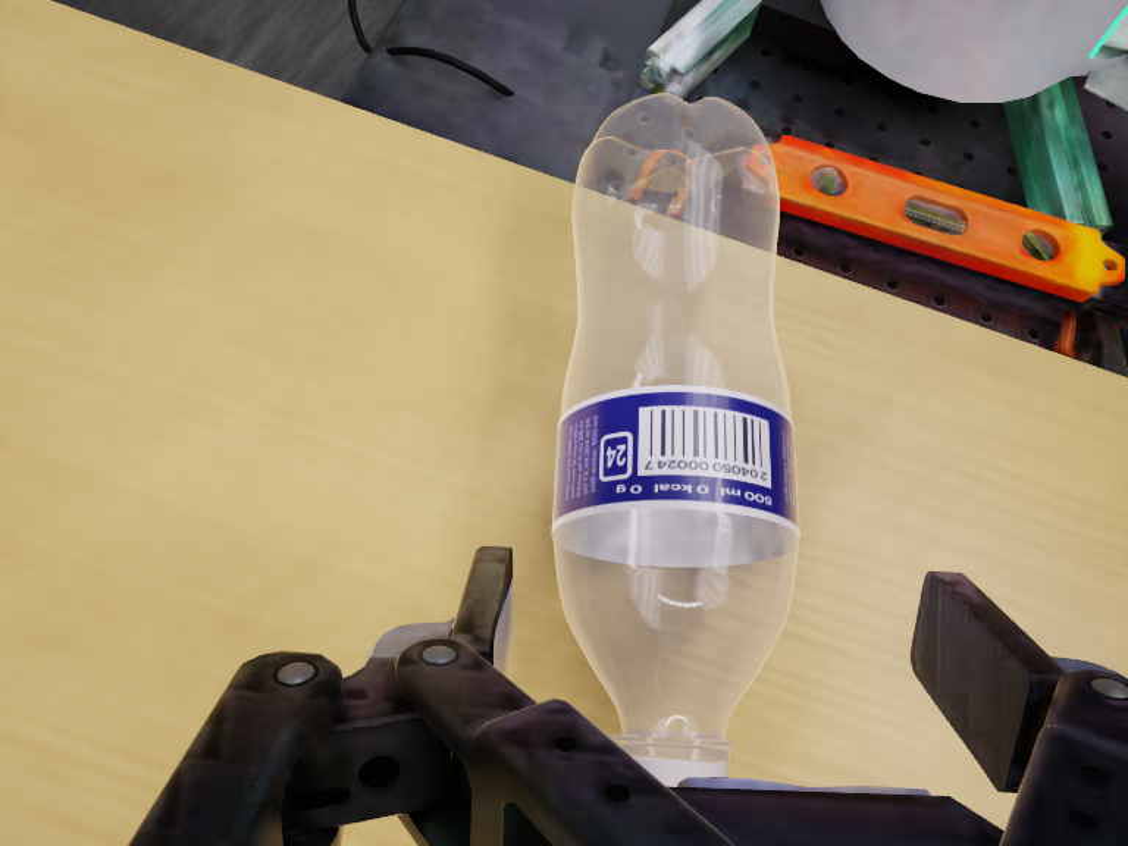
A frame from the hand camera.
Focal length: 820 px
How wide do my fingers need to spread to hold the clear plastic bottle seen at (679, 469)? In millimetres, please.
62 mm.
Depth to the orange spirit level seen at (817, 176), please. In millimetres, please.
414 mm.
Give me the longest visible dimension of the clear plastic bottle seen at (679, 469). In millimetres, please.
177 mm.
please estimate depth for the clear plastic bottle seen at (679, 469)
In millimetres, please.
194 mm.
